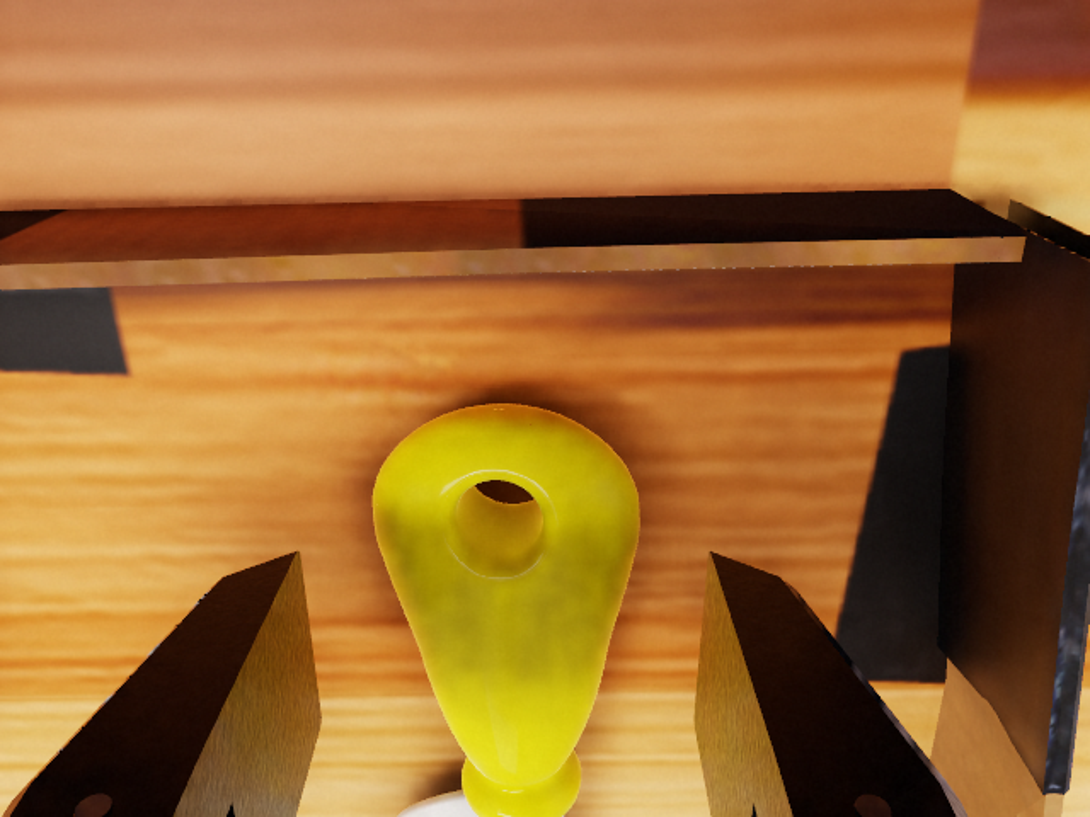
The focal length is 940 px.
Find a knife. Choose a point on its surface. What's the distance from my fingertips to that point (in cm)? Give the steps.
Where the fingertips would meet: at (506, 639), depth ≈ 11.0 cm
Knife: at (561, 584), depth ≈ 10.9 cm
Ahead = object depth − fingertip depth = 10.9 − 11.0 = -0.1 cm
Right of the fingertips ≈ 0.6 cm
Down from the fingertips ≈ -0.7 cm
Distance = √(ahead² + right² + down²) = √((-0.1)² + 0.6² + (-0.7)²) = 0.9 cm
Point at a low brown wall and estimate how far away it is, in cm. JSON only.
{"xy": [82, 249], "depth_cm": 9.1}
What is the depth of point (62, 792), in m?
0.071
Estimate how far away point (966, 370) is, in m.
0.109
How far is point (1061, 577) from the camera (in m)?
0.095
